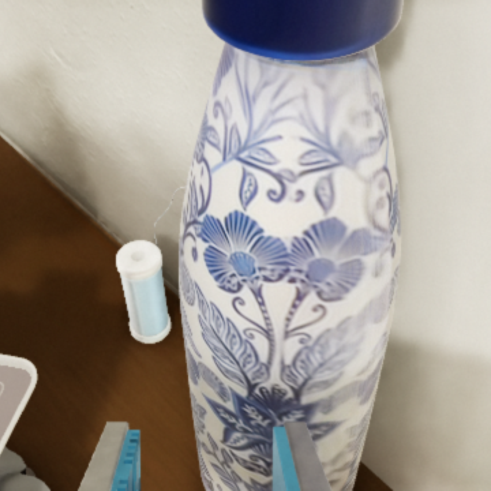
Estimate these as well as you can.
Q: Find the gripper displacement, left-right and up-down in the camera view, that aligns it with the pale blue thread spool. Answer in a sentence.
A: To aim the arm at the pale blue thread spool, jog it 34 mm left and 11 mm up.
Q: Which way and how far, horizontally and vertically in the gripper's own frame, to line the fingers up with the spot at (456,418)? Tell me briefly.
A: The gripper should go 98 mm right and 23 mm down.
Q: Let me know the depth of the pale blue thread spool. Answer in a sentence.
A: In camera coordinates, the pale blue thread spool has a depth of 368 mm.
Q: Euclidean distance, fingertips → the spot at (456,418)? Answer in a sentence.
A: The gap from the gripper tips to the spot at (456,418) is around 133 mm.
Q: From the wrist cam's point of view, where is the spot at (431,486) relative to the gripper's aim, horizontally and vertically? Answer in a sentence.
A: The sideways and vertical offset from the gripper's axis to the spot at (431,486) is 101 mm right and 69 mm down.
